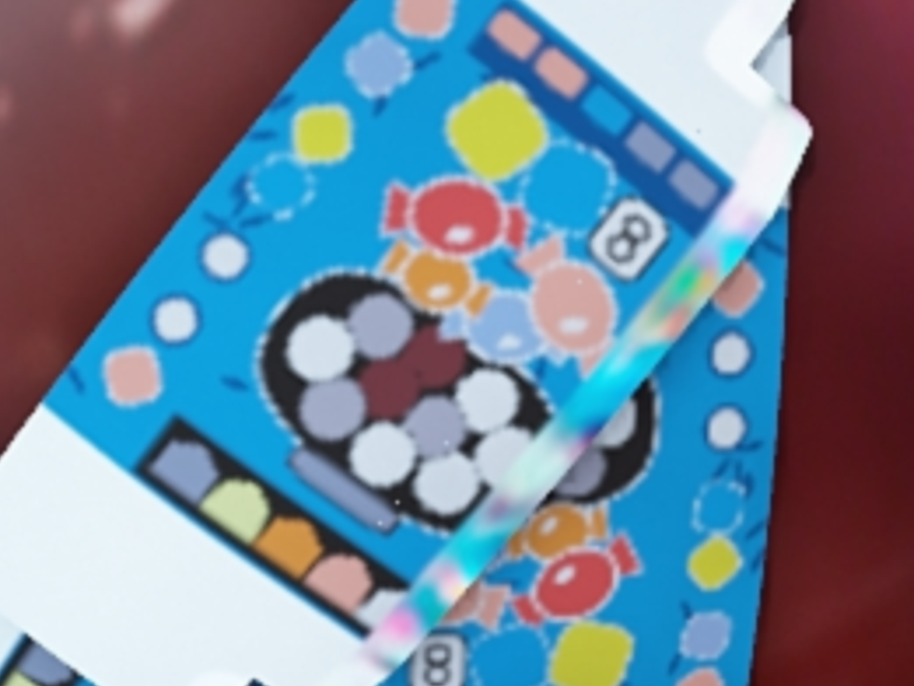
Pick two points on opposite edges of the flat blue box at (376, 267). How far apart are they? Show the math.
Actual size ~ 5.9 cm
Opposite edges: (232, 150), (591, 441)
Size in pixels = sqrt((591 - 232)**2 + (441 - 150)**2) = 462 px
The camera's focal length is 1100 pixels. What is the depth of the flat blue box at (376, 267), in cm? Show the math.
Distance from the camera = focal length * actual size / size in pixels = 1100 * 5.9 / 462 = 14.0 cm
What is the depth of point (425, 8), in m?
0.13
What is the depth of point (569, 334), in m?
0.14
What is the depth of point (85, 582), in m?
0.14
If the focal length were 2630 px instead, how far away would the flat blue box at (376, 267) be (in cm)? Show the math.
Distance from the camera = focal length * actual size / size in pixels = 2630 * 5.9 / 462 = 33.6 cm
